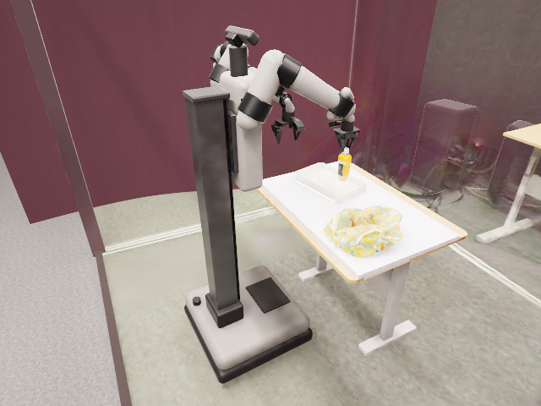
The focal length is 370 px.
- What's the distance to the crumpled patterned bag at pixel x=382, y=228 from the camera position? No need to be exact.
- Somewhere near 138 cm.
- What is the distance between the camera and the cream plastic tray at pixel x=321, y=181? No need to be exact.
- It's roughly 186 cm from the lens.
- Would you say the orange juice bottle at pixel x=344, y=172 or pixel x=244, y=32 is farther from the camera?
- The farther one is the orange juice bottle at pixel x=344, y=172.
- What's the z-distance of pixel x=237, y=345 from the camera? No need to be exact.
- Maybe 160 cm.
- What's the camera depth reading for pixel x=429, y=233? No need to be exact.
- It's about 149 cm away.
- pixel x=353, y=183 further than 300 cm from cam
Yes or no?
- No
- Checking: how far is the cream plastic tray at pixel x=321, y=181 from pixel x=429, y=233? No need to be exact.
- Roughly 58 cm.
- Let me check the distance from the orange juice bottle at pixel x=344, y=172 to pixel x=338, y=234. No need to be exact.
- Approximately 38 cm.
